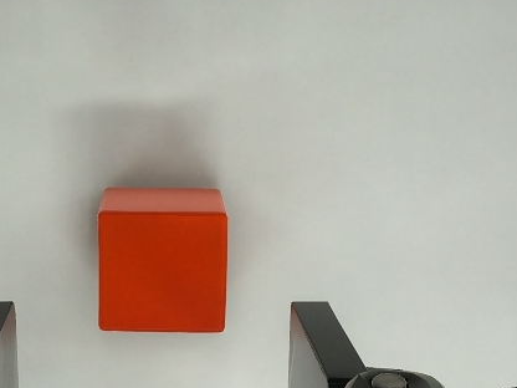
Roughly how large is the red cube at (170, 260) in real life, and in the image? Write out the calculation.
Actual size ≈ 2.9 cm
Opposite edges: (98, 260), (227, 260)
Size in pixels = 227 − 98 = 129 px
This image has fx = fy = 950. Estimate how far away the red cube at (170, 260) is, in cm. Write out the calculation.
Depth = focal length × actual size / size in pixels = 950 × 2.9 / 129 = 21.4 cm
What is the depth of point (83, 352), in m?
0.26
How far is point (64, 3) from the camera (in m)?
0.23
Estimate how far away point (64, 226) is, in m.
0.25
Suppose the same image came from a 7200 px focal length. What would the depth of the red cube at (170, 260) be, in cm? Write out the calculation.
Depth = focal length × actual size / size in pixels = 7200 × 2.9 / 129 = 161.9 cm
